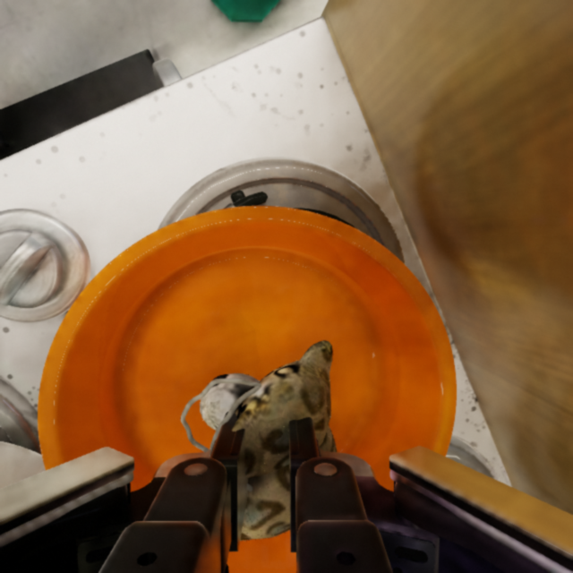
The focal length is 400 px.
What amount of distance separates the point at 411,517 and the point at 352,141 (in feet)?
0.58

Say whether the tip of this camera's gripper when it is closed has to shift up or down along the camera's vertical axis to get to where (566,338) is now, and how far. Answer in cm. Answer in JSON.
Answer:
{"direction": "up", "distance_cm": 2.8}

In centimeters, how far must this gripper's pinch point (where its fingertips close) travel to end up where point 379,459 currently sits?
8.4

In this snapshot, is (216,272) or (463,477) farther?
(216,272)

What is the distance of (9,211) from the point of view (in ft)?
0.59

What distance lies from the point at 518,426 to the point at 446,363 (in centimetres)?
8.1

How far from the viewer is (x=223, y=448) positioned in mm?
95

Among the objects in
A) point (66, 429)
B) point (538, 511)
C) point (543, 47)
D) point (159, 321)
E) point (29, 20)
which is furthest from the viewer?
point (29, 20)

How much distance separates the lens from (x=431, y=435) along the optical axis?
17.0 cm

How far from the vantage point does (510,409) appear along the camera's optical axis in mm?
206

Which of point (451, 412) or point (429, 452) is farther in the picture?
point (451, 412)

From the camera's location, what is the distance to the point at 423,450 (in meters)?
0.08

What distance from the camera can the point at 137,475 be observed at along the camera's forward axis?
178 mm

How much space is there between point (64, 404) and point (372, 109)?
0.18m

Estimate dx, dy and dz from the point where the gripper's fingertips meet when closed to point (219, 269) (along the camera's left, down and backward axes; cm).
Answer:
(2.5, -5.4, -5.7)

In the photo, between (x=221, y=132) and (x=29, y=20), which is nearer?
(x=221, y=132)

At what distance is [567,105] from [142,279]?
0.466 feet

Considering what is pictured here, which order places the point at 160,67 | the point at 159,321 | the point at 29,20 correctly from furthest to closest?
the point at 29,20
the point at 160,67
the point at 159,321

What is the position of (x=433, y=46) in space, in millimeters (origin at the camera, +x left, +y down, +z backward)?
(-49, -81, -135)

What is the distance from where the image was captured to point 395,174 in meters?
0.20

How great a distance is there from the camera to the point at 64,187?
7.38 inches

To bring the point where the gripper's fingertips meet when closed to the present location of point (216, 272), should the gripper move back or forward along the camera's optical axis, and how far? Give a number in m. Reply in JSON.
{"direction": "forward", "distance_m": 0.057}

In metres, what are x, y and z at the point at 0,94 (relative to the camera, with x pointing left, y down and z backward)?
(0.475, -0.319, -0.668)

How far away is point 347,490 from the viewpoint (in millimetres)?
73

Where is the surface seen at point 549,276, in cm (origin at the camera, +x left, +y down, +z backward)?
(-8.8, -0.3, -13.5)

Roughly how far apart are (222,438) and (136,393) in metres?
0.10

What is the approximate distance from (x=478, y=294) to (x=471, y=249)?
24mm
